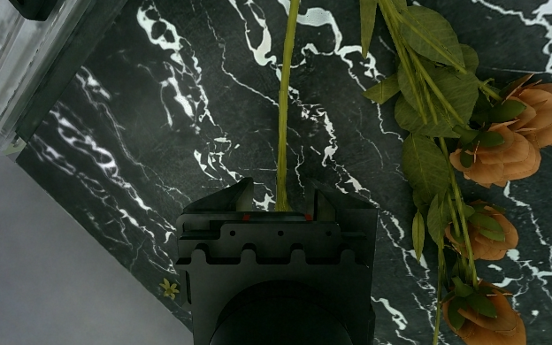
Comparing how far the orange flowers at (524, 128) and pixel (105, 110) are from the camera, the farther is pixel (105, 110).
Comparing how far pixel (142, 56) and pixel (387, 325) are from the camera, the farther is pixel (387, 325).
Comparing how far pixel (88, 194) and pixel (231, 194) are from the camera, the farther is pixel (88, 194).
